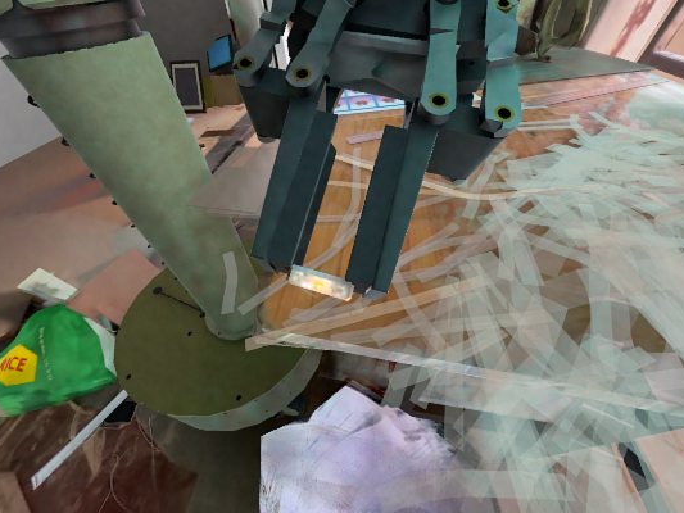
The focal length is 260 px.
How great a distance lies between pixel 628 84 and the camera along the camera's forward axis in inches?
21.75

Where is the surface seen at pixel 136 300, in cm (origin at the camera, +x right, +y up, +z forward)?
(-63.9, -13.6, 76.0)

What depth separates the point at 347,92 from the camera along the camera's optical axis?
620 millimetres

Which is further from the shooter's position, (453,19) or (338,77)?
(338,77)

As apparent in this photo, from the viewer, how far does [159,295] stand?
771 millimetres

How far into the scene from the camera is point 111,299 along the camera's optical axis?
1.159m

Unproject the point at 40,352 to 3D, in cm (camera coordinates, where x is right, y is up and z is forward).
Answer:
(-98.6, -31.1, 77.5)

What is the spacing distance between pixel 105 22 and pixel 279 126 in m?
0.323

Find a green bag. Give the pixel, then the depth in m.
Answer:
(76, 345), 0.832 m

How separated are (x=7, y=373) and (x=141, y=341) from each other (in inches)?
21.03

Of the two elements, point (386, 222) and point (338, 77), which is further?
point (338, 77)

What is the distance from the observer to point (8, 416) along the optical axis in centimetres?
83.6

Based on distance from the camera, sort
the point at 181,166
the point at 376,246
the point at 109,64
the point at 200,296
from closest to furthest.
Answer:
the point at 376,246, the point at 109,64, the point at 181,166, the point at 200,296

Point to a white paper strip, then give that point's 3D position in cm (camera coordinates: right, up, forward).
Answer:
[62, 458], at (-89.2, -64.2, 76.1)

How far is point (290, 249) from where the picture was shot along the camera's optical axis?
75mm

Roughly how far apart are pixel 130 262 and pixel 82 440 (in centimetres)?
83.5

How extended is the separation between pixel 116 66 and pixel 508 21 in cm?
37.8

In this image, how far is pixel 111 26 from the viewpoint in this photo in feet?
0.863

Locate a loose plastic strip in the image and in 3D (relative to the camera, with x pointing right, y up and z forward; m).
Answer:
(266,337), at (-0.063, -0.067, 0.210)

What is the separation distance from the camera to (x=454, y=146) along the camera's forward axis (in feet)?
0.306

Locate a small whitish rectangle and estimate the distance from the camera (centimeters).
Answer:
(315,280), 7.8 centimeters
